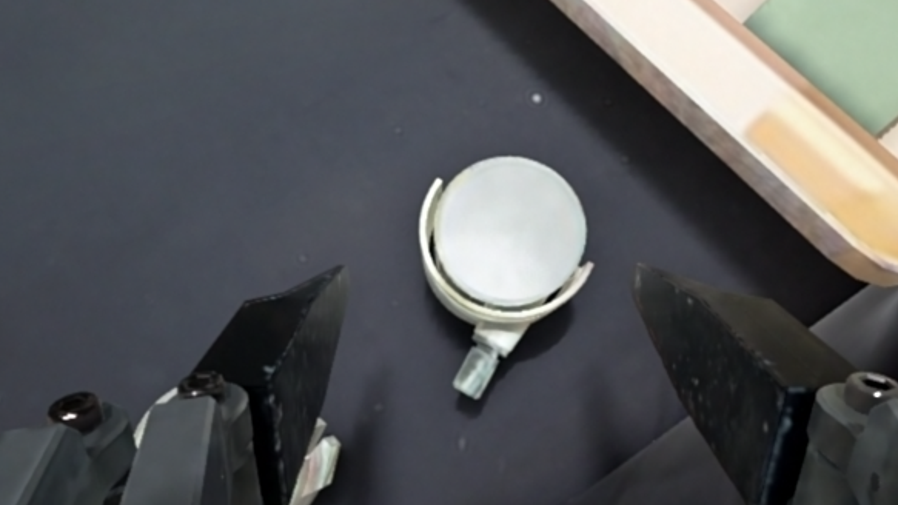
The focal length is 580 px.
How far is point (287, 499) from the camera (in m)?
0.08
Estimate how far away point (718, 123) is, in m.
0.16
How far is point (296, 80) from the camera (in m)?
0.22
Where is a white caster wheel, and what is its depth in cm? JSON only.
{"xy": [495, 234], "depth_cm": 16.0}
